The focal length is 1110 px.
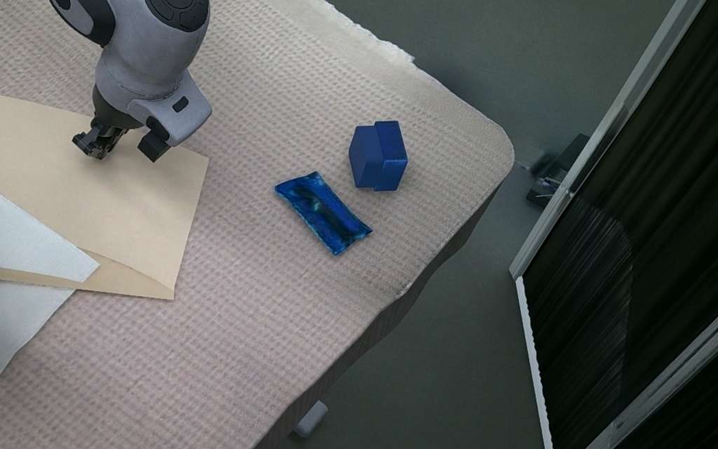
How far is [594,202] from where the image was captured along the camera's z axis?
1.950 metres

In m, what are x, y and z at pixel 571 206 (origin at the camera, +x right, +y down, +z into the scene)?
(0.392, -0.033, 2.043)

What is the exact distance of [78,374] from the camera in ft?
3.960

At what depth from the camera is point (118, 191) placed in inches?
52.90

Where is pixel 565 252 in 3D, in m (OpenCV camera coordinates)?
(0.384, 0.051, 2.059)

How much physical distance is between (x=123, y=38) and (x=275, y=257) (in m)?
0.352

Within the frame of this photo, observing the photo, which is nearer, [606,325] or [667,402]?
[667,402]

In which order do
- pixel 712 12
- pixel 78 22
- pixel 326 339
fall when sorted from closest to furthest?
pixel 78 22
pixel 326 339
pixel 712 12

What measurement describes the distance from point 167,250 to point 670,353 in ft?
2.580

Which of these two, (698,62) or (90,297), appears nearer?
(90,297)

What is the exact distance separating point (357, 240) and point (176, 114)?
301 millimetres

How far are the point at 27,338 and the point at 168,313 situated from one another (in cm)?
15.7

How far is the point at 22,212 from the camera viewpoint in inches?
51.10

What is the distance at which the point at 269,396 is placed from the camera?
4.063ft

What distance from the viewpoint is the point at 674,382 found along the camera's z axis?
5.288ft

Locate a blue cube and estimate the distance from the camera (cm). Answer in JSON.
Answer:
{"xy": [371, 144], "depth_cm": 138.3}

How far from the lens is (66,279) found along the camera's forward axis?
126.2cm

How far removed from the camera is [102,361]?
1221mm
